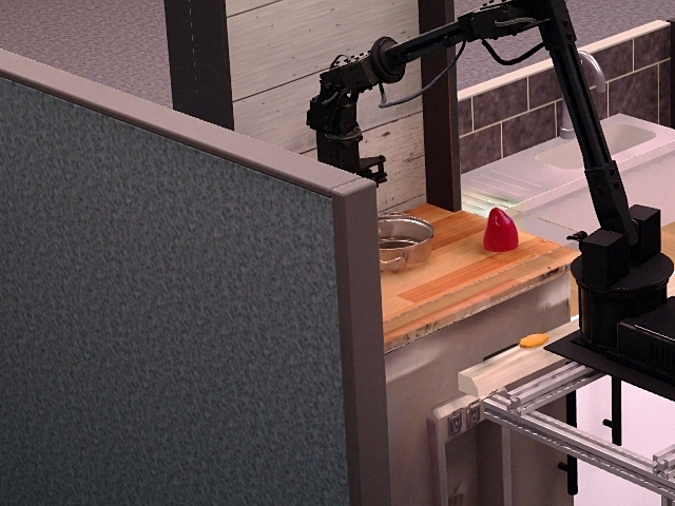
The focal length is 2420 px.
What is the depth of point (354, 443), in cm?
234.0
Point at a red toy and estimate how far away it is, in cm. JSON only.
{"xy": [498, 236], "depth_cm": 274.7}
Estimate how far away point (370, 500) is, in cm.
237.3
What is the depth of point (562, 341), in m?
2.510
